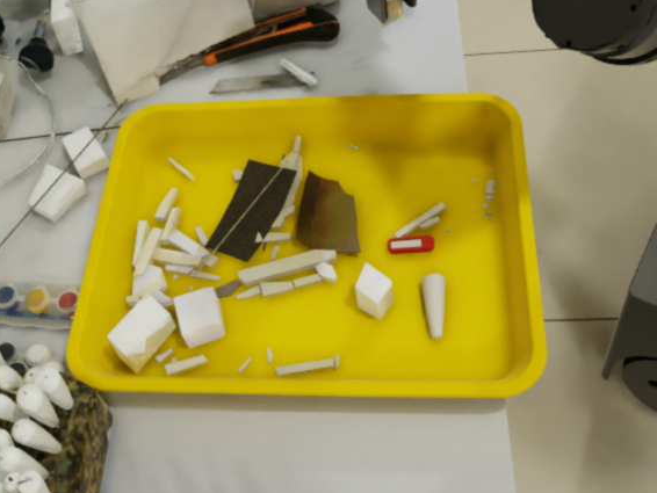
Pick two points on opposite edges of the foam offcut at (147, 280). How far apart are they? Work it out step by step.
Actual size ≈ 2.7 cm
Opposite edges: (132, 285), (163, 276)
Apparent size = sqrt((163 - 132)^2 + (285 - 276)^2) = 32 px
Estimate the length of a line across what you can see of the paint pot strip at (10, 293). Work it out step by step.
Actual size ≈ 4.2 cm
Opposite edges: (8, 324), (12, 275)
Apparent size = sqrt((12 - 8)^2 + (324 - 275)^2) = 49 px
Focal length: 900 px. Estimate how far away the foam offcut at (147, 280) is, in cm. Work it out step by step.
Depth = focal length * actual size / apparent size = 900 * 2.7 / 32 = 75.9 cm
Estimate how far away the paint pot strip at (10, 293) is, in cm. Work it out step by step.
Depth = focal length * actual size / apparent size = 900 * 4.2 / 49 = 77.1 cm
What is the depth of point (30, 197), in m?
0.813
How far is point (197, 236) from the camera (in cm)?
77.3
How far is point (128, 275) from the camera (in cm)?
75.7
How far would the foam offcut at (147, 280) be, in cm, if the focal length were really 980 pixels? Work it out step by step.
Depth = focal length * actual size / apparent size = 980 * 2.7 / 32 = 82.7 cm
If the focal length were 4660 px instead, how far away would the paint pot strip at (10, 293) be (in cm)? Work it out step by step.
Depth = focal length * actual size / apparent size = 4660 * 4.2 / 49 = 399.4 cm
